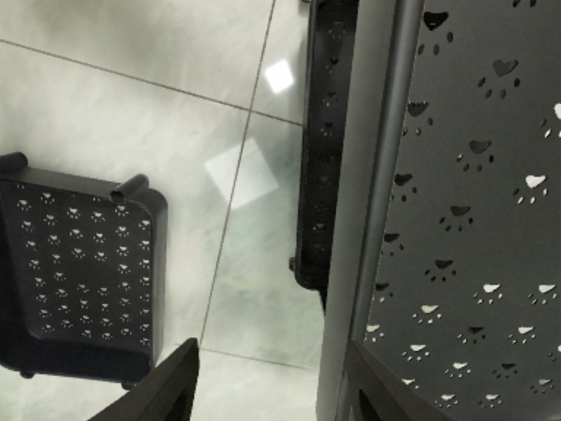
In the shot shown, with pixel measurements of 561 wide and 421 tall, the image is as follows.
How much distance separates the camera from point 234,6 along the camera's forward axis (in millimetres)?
453

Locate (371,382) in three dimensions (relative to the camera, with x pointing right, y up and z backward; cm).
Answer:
(2.5, -4.8, -7.9)

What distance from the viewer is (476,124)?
7.68 inches

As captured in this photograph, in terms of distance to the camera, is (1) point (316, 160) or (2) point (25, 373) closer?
(1) point (316, 160)

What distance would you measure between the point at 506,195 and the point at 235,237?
481 millimetres

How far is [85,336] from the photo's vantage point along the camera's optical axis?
2.352ft

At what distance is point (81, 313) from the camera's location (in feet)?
2.251

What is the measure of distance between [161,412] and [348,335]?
115 mm

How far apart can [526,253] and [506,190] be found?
0.064 m

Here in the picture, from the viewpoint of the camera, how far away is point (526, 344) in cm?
27.6

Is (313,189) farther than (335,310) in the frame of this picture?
Yes

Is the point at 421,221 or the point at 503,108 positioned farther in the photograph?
the point at 421,221

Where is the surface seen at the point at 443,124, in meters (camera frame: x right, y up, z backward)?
(0.108, 0.057, -0.195)

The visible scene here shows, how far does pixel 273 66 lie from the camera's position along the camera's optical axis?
19.16 inches

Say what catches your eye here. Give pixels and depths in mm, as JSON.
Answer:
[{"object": "black rack tray", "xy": [10, 285], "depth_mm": 624}]

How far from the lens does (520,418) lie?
1.053ft

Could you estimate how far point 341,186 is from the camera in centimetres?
20.2

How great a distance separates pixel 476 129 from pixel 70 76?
1.940 feet
